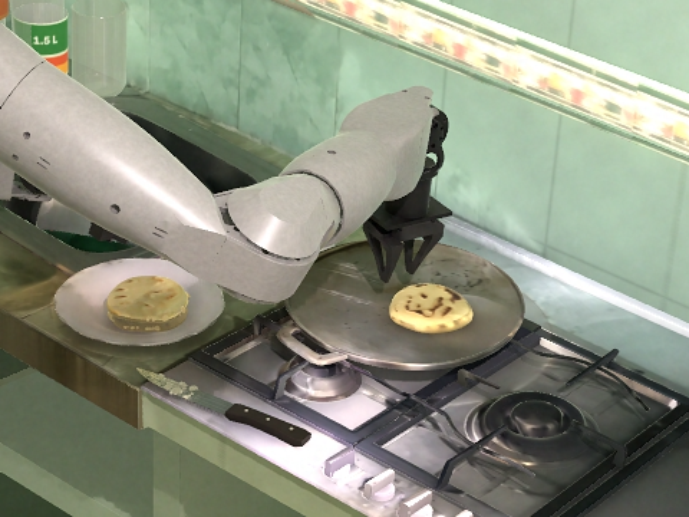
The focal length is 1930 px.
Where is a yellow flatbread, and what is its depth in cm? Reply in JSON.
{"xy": [147, 295], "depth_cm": 253.0}
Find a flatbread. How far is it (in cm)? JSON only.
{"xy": [422, 308], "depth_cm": 251.0}
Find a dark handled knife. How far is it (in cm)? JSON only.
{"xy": [216, 404], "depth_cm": 237.2}
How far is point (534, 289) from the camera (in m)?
2.69
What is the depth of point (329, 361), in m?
2.42
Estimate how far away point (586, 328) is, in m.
2.61
